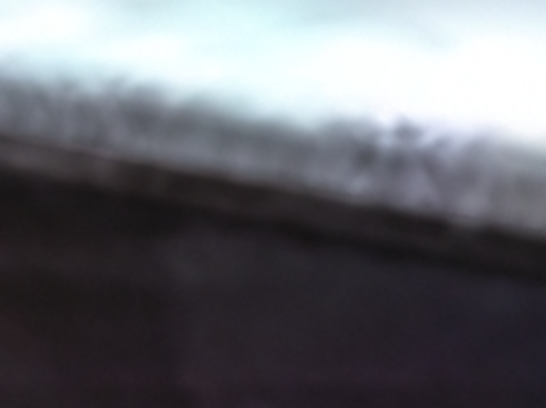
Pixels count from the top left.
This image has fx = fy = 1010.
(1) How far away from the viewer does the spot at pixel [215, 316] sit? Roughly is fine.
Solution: Roughly 8 centimeters
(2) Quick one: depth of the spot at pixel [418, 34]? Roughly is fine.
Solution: Roughly 8 centimeters
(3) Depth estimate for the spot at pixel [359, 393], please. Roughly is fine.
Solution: Roughly 8 centimeters
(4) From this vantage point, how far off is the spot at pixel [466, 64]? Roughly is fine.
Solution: Roughly 8 centimeters
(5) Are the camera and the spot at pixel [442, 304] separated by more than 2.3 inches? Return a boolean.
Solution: True
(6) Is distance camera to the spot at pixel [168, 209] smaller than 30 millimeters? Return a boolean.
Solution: False
